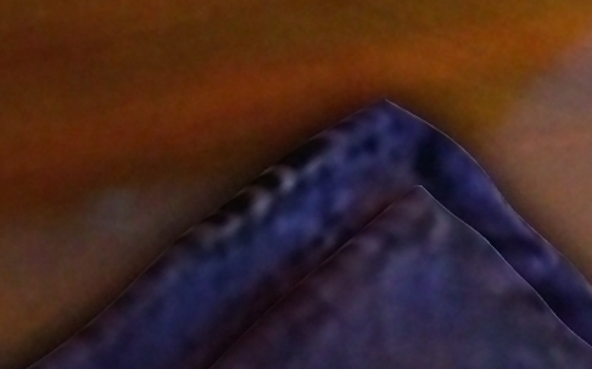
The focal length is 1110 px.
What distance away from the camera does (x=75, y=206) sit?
116mm

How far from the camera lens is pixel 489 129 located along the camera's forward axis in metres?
0.116

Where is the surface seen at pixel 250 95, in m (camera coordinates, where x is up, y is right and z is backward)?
(0.009, -0.005, -0.117)

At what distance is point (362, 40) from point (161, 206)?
2.7 centimetres

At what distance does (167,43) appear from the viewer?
0.117m

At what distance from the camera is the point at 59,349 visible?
0.350 feet

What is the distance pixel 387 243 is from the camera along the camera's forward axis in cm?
10.4

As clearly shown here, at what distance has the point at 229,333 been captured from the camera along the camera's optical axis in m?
0.107

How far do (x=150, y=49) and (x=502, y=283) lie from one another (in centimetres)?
4.4

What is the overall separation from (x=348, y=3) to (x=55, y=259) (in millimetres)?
40

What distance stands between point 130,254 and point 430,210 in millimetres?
32

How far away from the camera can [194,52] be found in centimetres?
11.7

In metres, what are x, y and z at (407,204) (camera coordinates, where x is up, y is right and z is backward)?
(-0.002, 0.011, -0.105)

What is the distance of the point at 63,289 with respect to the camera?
0.115 m

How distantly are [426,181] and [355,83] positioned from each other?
15 mm

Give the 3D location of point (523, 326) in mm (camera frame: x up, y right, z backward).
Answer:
(-13, 22, -103)

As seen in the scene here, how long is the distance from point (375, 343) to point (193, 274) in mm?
19

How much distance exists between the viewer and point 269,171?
108 mm
